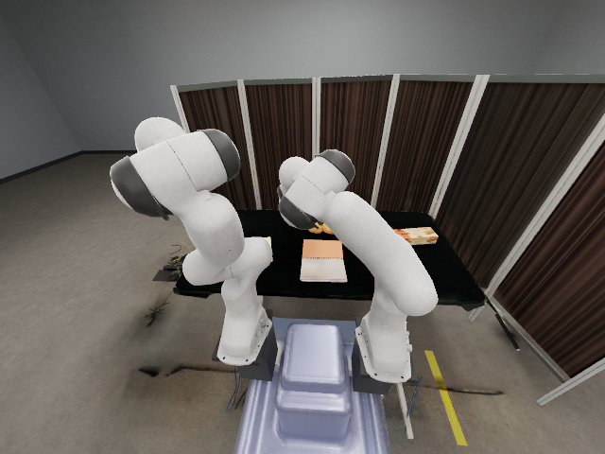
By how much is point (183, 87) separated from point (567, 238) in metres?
2.00

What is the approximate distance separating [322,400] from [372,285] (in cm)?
49.1

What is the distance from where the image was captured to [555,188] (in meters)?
1.05

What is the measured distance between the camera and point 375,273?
1.828 ft

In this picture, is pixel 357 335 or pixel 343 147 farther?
pixel 343 147

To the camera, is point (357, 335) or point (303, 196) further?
point (357, 335)

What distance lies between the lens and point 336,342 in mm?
778

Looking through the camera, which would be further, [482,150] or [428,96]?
[428,96]

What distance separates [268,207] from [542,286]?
182.6 centimetres

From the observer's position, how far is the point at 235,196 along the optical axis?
1711 mm

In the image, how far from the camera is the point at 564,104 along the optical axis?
92.7 cm

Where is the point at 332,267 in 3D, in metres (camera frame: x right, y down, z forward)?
(0.147, 0.198, 1.101)

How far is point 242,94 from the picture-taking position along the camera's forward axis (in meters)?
1.50

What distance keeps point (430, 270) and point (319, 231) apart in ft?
1.96

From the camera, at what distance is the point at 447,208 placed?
1.42 m

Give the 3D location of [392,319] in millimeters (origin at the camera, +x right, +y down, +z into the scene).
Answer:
(269, 274, 664)

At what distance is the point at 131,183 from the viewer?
34.7 centimetres
